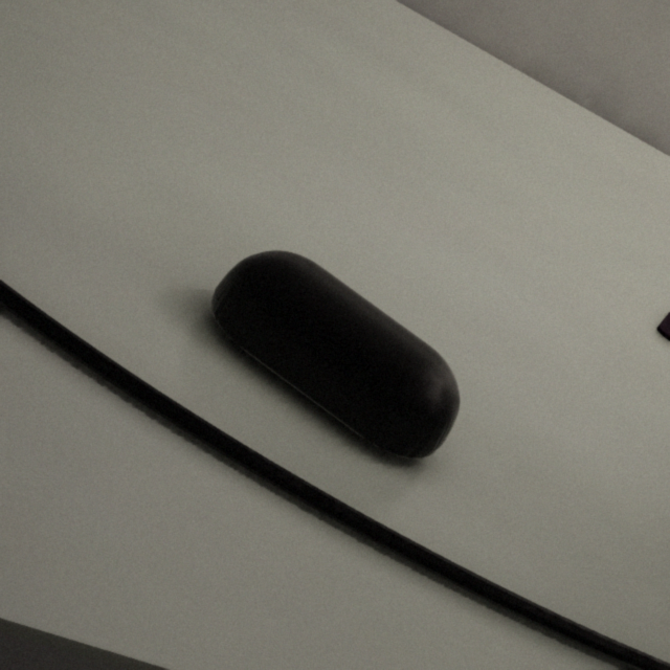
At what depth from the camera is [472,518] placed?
591mm

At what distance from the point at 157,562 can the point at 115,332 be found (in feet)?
0.423

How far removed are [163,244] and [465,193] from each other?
0.400m

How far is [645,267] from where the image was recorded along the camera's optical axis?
1.130m

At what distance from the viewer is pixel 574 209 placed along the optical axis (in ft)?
3.794

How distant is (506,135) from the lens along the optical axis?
1.245m

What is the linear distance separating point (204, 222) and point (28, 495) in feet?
0.909

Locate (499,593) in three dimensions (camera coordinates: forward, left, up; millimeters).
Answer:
(537, -57, -89)

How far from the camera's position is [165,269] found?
2.048ft

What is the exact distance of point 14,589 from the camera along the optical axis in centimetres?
39.5

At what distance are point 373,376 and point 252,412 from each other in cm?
5.1

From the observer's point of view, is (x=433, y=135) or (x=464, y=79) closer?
(x=433, y=135)

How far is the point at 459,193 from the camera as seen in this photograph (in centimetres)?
100.1

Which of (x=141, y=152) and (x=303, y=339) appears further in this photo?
(x=141, y=152)

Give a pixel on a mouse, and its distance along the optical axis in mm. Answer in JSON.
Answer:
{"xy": [251, 306], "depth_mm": 588}

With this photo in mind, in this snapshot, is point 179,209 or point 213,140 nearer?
point 179,209

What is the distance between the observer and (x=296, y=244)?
739 millimetres

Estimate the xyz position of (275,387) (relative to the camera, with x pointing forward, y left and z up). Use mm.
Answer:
(589, 22, -20)
